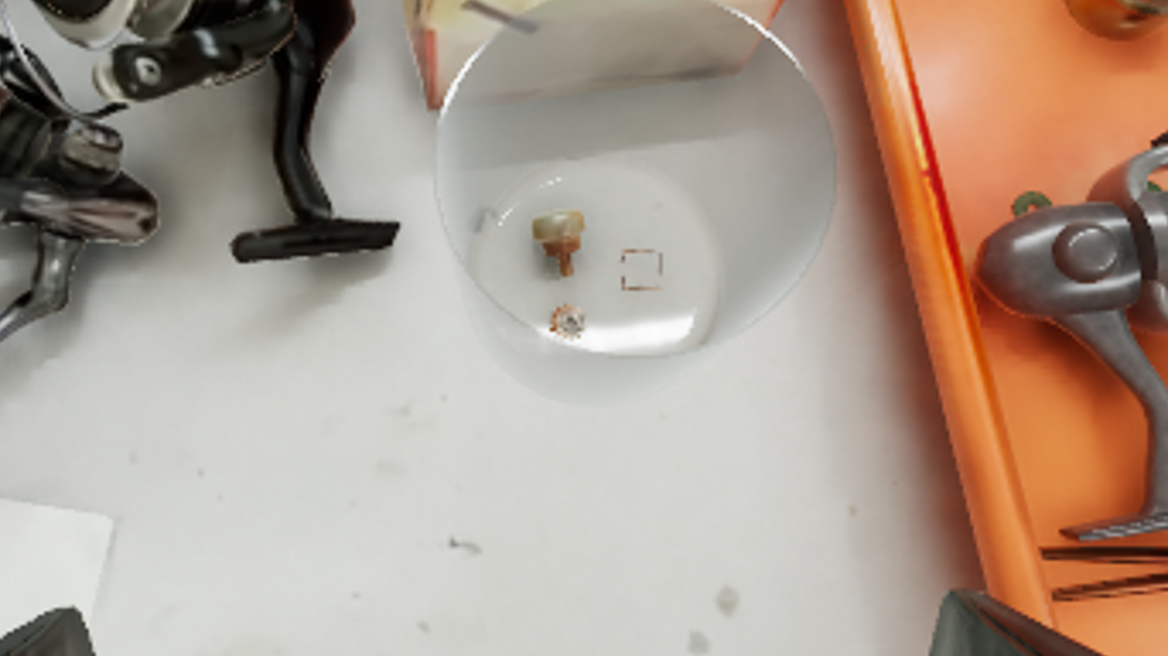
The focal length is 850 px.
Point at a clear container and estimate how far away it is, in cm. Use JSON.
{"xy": [630, 117], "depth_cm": 23.9}
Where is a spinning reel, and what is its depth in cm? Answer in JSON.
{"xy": [233, 11], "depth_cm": 23.1}
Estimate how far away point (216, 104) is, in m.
0.28
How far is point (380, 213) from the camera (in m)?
0.27
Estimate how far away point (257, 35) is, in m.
0.23
